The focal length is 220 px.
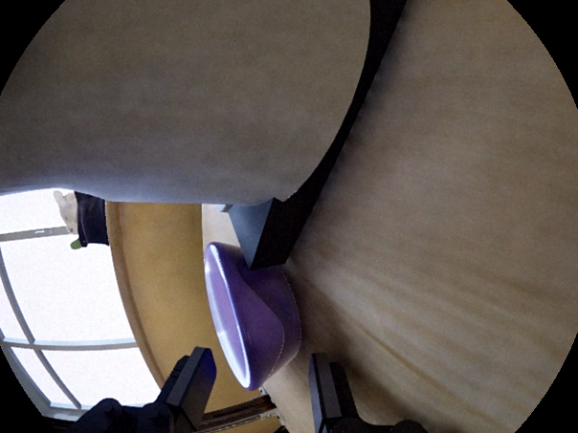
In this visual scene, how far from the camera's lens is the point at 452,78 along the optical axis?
0.037 meters

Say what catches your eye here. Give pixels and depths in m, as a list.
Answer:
- purple bowl [249,320]: 0.088 m
- dark bag [80,221]: 0.394 m

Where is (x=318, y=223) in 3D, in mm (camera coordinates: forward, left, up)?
(94, -13, -3)

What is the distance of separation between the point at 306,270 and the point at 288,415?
166mm

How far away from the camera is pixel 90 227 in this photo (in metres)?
0.402

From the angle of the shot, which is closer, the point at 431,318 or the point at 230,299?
the point at 431,318

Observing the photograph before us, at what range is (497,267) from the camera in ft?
0.110

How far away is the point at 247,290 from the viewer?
0.317 feet

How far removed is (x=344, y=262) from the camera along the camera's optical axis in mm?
82

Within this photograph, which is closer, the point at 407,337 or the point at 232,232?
the point at 407,337

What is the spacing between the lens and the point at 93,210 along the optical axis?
40.9 centimetres

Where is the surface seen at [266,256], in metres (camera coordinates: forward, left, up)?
(0.104, 0.011, -0.020)

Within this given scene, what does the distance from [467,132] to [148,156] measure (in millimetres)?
84

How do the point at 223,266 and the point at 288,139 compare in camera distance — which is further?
the point at 223,266

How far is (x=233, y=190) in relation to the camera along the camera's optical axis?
0.243ft

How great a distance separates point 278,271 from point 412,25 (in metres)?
0.131

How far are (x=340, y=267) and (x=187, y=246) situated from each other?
59.2 centimetres

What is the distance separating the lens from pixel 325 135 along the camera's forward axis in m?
0.054
